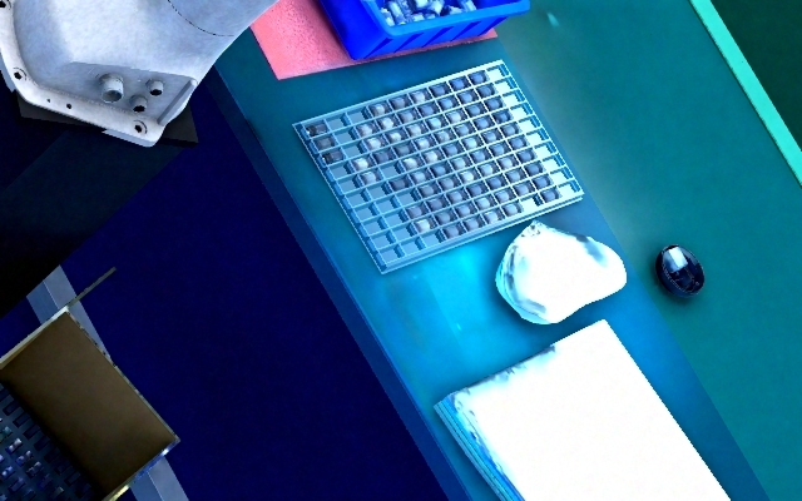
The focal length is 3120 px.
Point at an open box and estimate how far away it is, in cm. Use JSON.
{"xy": [45, 366], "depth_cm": 326.9}
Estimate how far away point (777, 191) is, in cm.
358.5
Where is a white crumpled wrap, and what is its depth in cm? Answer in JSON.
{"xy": [555, 262], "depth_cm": 320.7}
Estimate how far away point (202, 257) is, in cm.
405.6
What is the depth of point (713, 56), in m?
3.640
